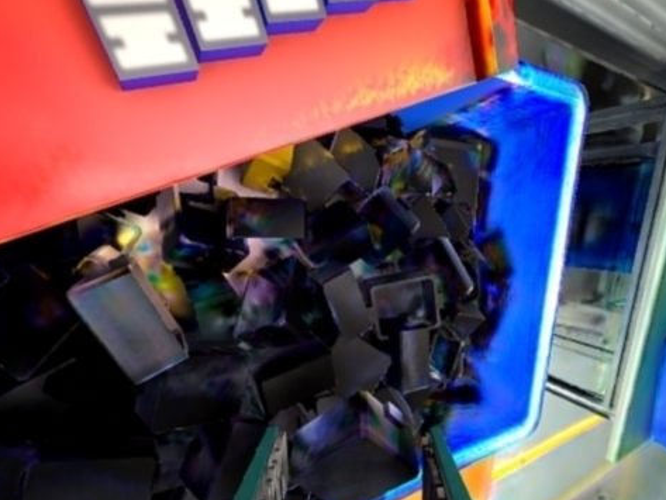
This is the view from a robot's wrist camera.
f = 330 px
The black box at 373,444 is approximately 0.048 metres in width.
